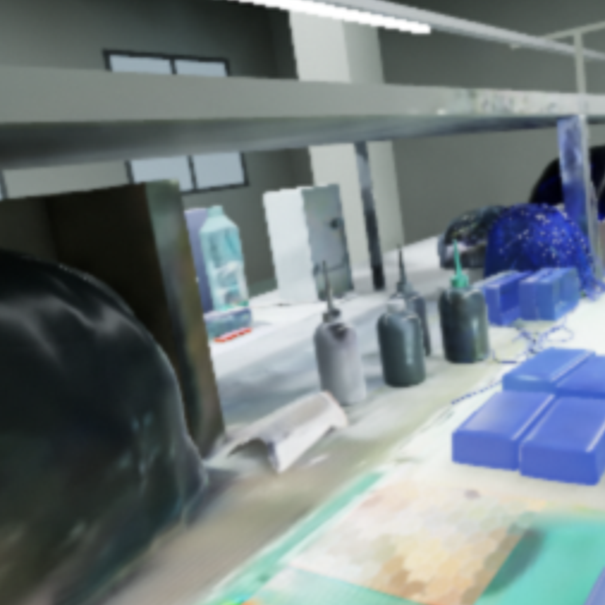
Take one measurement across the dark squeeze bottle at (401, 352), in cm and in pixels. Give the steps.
Actual span ≈ 10.8 cm
Edges: (396, 313), (407, 387)
Span in pixels = √((407 − 396)² + (387 − 313)²) = 75 px
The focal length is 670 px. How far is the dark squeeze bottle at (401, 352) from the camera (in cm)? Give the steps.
Depth = focal length × actual span ÷ span in pixels = 670 × 10.8 ÷ 75 = 96.5 cm
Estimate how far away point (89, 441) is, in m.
0.561
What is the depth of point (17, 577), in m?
0.494
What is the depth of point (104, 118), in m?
0.469
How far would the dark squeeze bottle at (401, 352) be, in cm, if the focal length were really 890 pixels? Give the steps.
Depth = focal length × actual span ÷ span in pixels = 890 × 10.8 ÷ 75 = 128.2 cm
